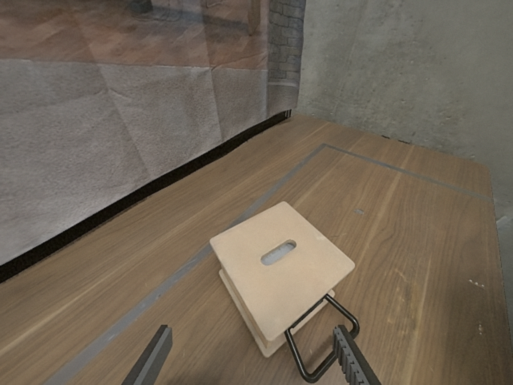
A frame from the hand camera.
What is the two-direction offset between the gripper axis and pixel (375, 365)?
It's 16.8 cm right and 17.3 cm down.
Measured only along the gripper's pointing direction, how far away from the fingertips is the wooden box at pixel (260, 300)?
Something like 10.8 cm.
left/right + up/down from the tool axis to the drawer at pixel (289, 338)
That's 4.4 cm right and 11.3 cm down.
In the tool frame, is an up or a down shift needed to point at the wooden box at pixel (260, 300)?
It's down.
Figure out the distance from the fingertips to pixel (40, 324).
It's 40.2 cm.
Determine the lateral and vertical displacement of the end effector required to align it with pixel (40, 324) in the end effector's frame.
It's 33.4 cm left and 14.2 cm down.
